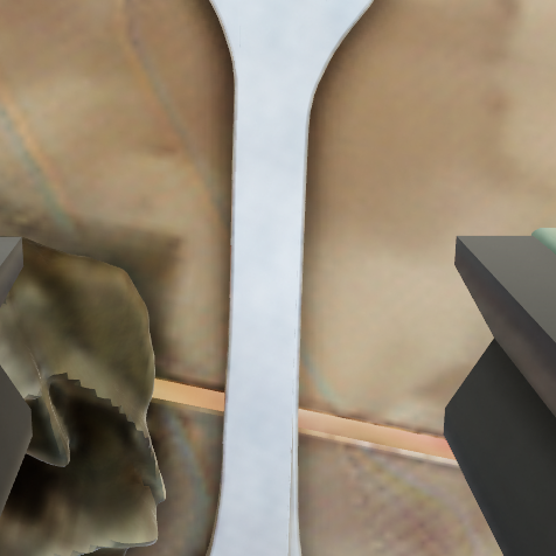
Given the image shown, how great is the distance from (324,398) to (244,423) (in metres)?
0.014

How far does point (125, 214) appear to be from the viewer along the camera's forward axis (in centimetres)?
15.7

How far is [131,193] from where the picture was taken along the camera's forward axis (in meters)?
0.156

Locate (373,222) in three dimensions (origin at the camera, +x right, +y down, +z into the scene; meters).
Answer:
(0.015, -0.009, 0.160)

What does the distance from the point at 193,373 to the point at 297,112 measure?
46mm

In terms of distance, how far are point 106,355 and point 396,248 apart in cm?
4.8

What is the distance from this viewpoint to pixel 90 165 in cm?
15.5

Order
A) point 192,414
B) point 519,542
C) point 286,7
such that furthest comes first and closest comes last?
point 192,414 → point 286,7 → point 519,542

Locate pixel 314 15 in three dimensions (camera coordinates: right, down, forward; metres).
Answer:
(0.005, -0.037, 0.145)

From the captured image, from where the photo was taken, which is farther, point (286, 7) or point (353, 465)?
point (353, 465)

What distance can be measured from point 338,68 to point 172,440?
0.066 metres

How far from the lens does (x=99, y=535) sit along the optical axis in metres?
0.147

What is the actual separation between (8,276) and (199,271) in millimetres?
69

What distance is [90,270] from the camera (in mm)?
155

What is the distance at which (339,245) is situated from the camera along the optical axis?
16.1cm

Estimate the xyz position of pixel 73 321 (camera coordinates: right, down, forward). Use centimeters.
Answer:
(-3.0, 0.6, 15.0)

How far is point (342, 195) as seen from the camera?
0.520 ft

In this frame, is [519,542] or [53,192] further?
[53,192]

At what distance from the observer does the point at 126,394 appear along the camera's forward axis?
15.4cm

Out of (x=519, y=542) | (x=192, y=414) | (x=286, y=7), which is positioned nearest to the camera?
(x=519, y=542)

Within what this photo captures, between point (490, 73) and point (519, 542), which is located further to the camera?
point (490, 73)

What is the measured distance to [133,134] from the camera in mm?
154
